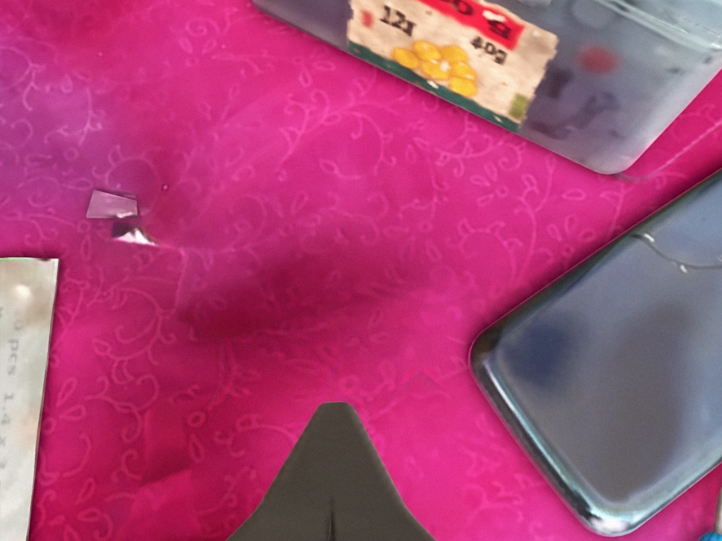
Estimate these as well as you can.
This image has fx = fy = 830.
- direct distance the small translucent flat scrap at (97, 205)–the spot at pixel (379, 128): 89 millimeters.
- viewer distance to the small translucent flat scrap at (97, 205): 242 millimeters.
- more distant of the spot at pixel (327, 71) / the spot at pixel (74, 307): The spot at pixel (327, 71).
